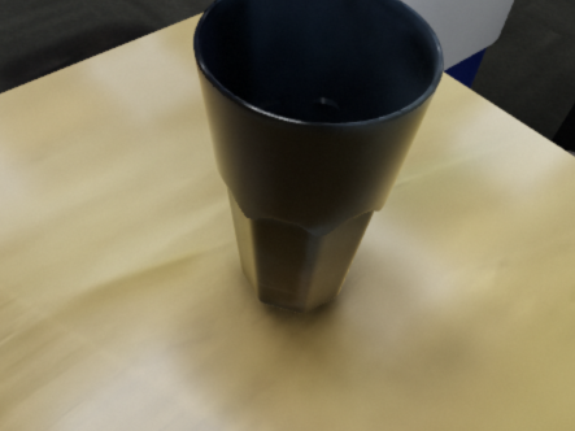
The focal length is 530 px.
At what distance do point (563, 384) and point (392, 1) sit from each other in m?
0.181

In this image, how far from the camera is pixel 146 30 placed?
5.727ft

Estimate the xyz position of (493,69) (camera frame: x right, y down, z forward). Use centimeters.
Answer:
(68.6, -48.5, 172.5)

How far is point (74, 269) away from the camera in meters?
0.257

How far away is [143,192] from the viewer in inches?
11.31

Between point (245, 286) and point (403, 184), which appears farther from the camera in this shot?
point (403, 184)

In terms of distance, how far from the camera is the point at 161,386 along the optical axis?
0.225 metres

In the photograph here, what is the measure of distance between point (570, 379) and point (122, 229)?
22.5cm

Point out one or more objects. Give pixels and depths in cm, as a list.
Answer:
- black cup (334, 129): 13.7 cm

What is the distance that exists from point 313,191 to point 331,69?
6.9 cm

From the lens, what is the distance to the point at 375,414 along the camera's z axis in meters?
0.221

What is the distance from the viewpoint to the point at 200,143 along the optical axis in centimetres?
31.1

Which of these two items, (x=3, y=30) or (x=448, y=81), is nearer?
(x=448, y=81)

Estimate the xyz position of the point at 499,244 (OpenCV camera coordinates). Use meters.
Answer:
(0.113, 0.016, 0.278)

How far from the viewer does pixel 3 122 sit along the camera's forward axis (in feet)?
1.028

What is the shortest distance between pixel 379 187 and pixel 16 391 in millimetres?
169

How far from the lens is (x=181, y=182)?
0.961 ft

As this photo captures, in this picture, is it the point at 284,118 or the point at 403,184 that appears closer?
the point at 284,118
